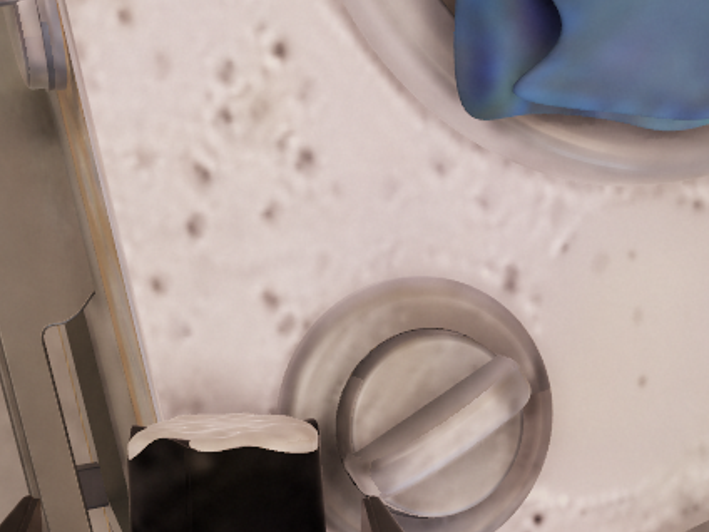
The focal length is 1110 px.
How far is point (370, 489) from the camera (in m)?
0.20
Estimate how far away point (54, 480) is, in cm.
33.2
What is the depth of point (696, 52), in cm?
19.2
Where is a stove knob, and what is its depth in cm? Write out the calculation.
Pixel: (403, 397)
Opposite edges: (348, 381), (513, 464)
Size in the image = √((513 - 348)² + (464 - 381)²) = 185 px
Physical size ≈ 3.5 cm
Depth = focal length · physical size / size in the image = 1110 · 3.5 / 185 = 21.0 cm
